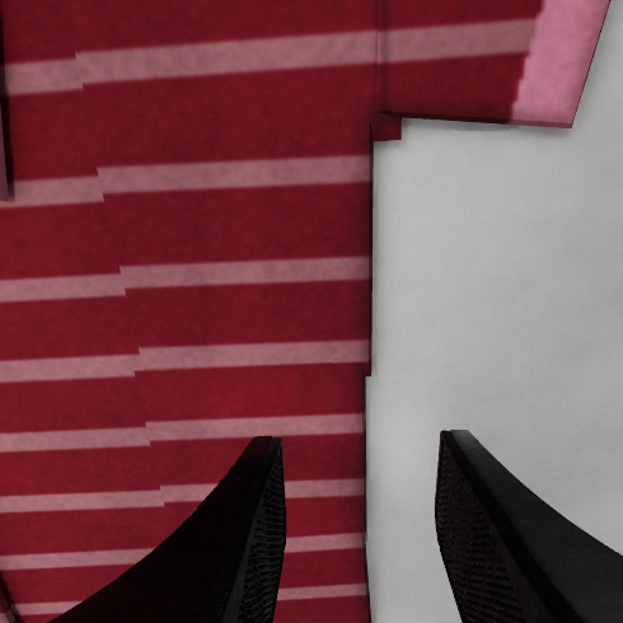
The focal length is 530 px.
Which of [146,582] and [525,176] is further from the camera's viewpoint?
[525,176]

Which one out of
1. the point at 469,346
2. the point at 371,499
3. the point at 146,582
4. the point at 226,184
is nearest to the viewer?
the point at 146,582

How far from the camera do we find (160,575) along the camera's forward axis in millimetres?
66

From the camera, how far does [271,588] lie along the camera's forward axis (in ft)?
0.320

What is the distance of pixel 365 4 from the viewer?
13.3 cm

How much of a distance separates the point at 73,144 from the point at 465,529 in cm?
13.1

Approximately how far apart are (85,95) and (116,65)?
11mm

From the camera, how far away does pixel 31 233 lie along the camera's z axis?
0.152 metres

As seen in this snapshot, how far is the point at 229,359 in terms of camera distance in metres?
0.164

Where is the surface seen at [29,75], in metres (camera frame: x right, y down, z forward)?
(-0.068, -0.056, 0.139)

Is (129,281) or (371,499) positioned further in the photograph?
(371,499)

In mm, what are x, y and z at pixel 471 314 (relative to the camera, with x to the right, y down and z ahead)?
(48, 2, 163)

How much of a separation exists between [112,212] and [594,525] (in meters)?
0.196

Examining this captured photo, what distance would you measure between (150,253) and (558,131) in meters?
0.114

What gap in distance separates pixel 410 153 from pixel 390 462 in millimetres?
100

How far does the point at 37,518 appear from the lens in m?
0.186

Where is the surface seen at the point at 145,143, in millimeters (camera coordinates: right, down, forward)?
(-42, -42, 143)

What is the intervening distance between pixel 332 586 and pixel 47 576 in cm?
11.1

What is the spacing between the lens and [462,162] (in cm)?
14.9

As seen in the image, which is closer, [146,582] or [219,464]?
[146,582]

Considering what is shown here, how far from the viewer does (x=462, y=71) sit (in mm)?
137

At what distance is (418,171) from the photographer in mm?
150

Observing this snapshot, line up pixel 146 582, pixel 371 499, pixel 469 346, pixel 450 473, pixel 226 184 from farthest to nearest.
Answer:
pixel 371 499
pixel 469 346
pixel 226 184
pixel 450 473
pixel 146 582
